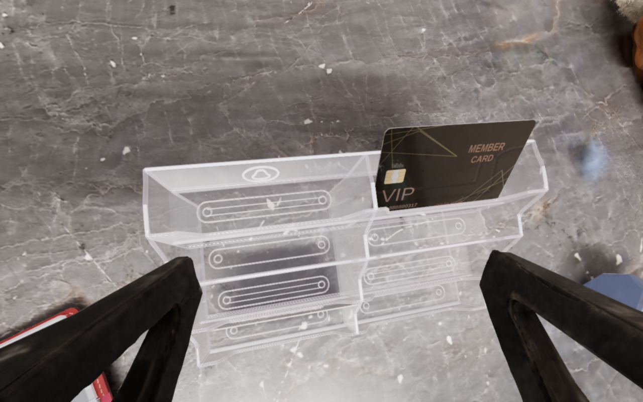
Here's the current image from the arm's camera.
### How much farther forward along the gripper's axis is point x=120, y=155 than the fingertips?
About 13.2 centimeters along the axis.

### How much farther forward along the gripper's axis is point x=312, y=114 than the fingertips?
About 18.0 centimeters along the axis.

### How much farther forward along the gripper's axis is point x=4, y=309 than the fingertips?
About 5.6 centimeters along the axis.

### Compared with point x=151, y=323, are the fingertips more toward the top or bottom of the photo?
The fingertips are nearer the top of the photo than point x=151, y=323.

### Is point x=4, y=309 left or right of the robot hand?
Confirmed: left.

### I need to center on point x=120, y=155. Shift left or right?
I'd say left.

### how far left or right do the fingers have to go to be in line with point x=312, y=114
Best guess: 1.5 centimeters left.

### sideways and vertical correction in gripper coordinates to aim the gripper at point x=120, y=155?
Go 15.4 centimeters left and 1.2 centimeters down.

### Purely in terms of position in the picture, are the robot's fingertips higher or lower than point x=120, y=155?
The robot's fingertips are lower in the picture.

